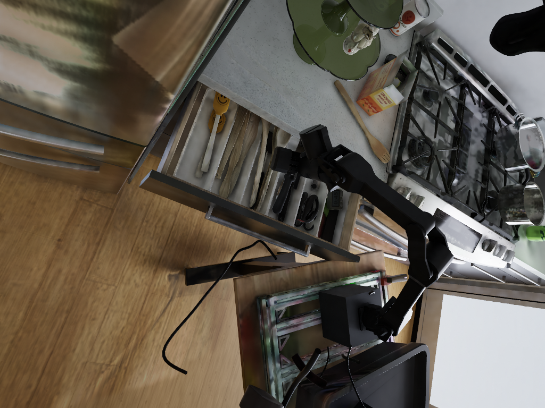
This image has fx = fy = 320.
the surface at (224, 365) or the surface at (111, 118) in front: the surface at (111, 118)
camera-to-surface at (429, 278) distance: 61.3 cm
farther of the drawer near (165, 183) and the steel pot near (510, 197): the steel pot
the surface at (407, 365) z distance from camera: 99.1 cm
